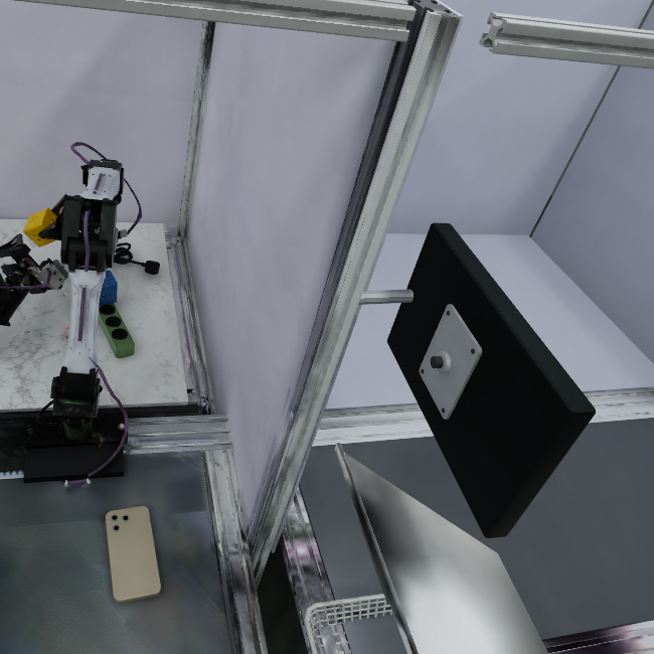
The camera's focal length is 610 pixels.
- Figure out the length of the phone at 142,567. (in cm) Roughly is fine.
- 16cm.
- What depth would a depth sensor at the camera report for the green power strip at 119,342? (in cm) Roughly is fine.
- 142cm.
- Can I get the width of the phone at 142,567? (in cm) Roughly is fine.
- 8cm.
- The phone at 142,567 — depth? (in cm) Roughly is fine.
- 103cm.
